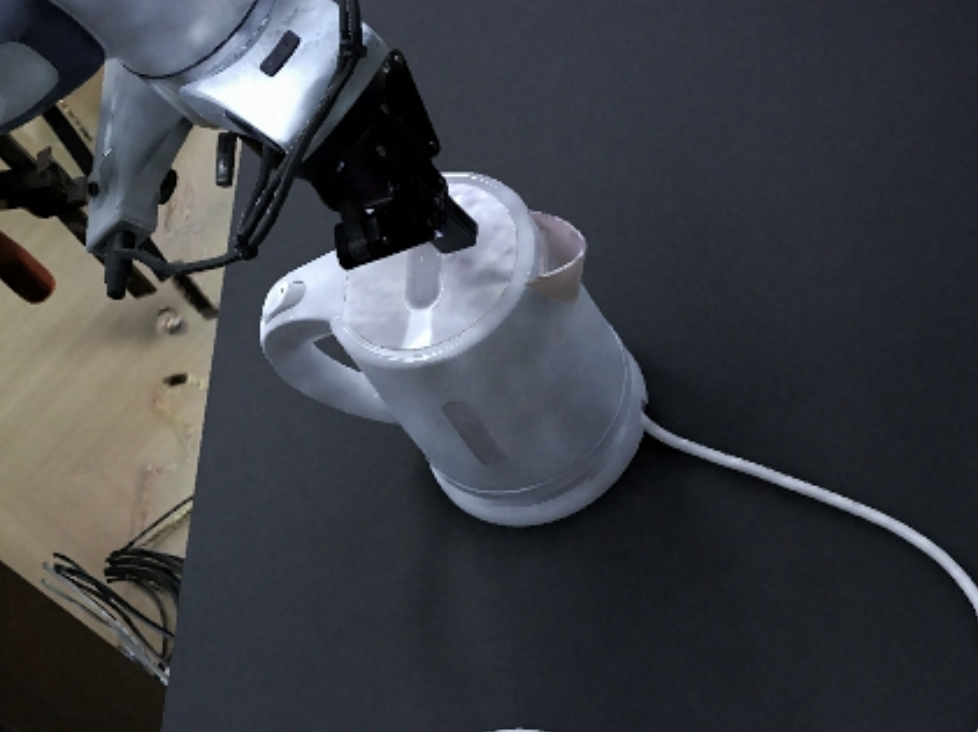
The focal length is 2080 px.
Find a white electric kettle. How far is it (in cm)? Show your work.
Position in the image: (542, 393)
Opposite edges: (403, 427), (537, 211)
Apparent size = sqrt((537 - 403)^2 + (427 - 211)^2) = 254 px
Actual size: about 14.3 cm
Distance from the camera = focal length * actual size / apparent size = 2080 * 14.3 / 254 = 117.1 cm
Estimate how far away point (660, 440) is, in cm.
120.7
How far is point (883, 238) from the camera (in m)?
1.215
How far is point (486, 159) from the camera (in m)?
1.370
